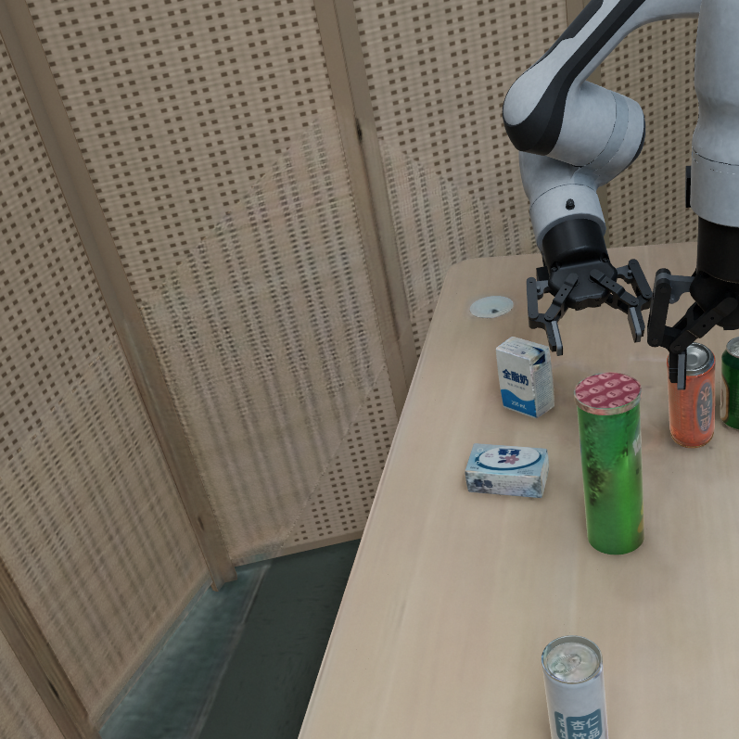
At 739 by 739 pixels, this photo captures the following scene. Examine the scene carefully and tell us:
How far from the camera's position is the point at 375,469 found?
2.179 metres

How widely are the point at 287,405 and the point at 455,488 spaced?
2.891 ft

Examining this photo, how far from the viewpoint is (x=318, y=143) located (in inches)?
70.62

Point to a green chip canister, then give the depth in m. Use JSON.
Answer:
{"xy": [625, 508], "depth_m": 1.041}

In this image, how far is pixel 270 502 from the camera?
2.188m

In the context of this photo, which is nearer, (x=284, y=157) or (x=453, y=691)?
(x=453, y=691)

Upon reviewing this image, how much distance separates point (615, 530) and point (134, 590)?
1254 mm

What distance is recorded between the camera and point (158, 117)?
1736mm

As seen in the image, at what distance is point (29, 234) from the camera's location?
169.1 cm

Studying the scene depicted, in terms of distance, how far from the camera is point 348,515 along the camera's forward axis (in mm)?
2234

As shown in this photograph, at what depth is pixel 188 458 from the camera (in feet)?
6.877

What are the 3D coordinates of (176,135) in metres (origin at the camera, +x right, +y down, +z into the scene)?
(-0.349, -0.422, 1.756)

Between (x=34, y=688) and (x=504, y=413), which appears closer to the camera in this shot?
(x=504, y=413)

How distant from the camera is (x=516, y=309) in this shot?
1616mm

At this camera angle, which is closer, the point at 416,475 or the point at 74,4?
the point at 416,475

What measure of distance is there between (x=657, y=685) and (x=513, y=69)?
4.164 feet

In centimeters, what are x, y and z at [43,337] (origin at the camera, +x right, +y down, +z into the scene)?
(-58.8, -5.5, 173.3)

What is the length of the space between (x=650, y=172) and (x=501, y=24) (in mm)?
503
